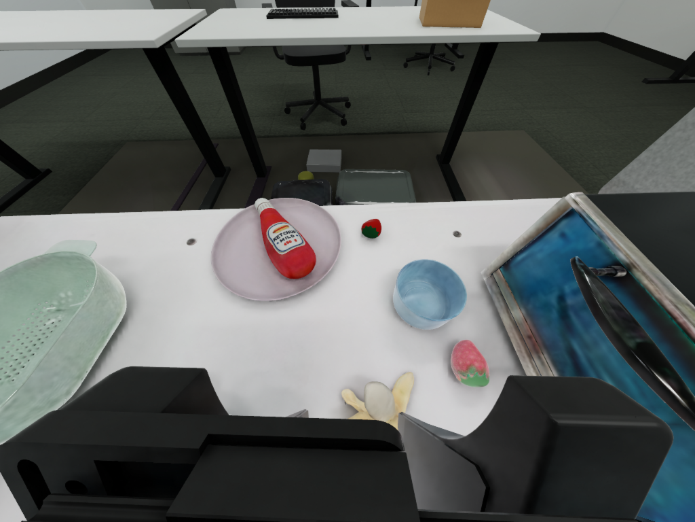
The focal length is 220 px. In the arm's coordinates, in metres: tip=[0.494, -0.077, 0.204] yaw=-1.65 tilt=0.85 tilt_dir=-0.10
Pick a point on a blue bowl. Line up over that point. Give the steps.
Blue bowl: pixel (444, 298)
Spot straight below the gripper: (350, 413)
Error right in the image ≈ 0.172 m
Error up in the image ≈ 0.180 m
Image right, in the arm's axes = (cos(yaw), sin(yaw)) = (cos(-1.65), sin(-1.65)) = (-0.079, -0.997)
Image up, in the arm's axes = (-sin(yaw), cos(yaw)) = (0.997, -0.079)
Move = error right × image right + error up × image up = 0.172 × (-0.079, -0.997) + 0.180 × (0.997, -0.079) = (0.166, -0.186) m
New position = tip + move = (0.494, -0.077) + (0.166, -0.186) = (0.660, -0.263) m
Length of the move = √(0.166² + (-0.186)²) = 0.249 m
Lined up already (within 0.02 m)? 0.249 ≥ 0.02, so no
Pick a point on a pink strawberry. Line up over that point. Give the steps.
Pink strawberry: pixel (464, 366)
Spot straight below the gripper: (350, 413)
Error right in the image ≈ 0.161 m
Error up in the image ≈ 0.060 m
Image right, in the arm's axes = (cos(yaw), sin(yaw)) = (cos(-1.65), sin(-1.65)) = (-0.079, -0.997)
Image up, in the arm's axes = (-sin(yaw), cos(yaw)) = (0.997, -0.079)
Move = error right × image right + error up × image up = 0.161 × (-0.079, -0.997) + 0.060 × (0.997, -0.079) = (0.047, -0.165) m
New position = tip + move = (0.494, -0.077) + (0.047, -0.165) = (0.541, -0.242) m
Length of the move = √(0.047² + (-0.165)²) = 0.172 m
Lined up already (within 0.02 m)? 0.172 ≥ 0.02, so no
